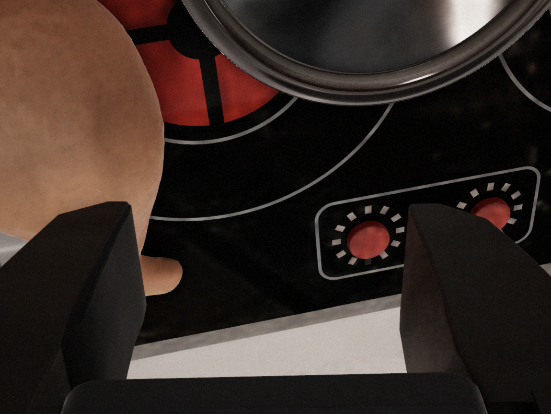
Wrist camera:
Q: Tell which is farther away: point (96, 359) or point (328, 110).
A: point (328, 110)
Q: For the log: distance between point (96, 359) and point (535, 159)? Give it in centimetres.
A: 15.1
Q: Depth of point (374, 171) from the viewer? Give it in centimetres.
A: 19.1
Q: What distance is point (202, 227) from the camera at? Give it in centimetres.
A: 19.1
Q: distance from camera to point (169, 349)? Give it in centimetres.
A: 21.5
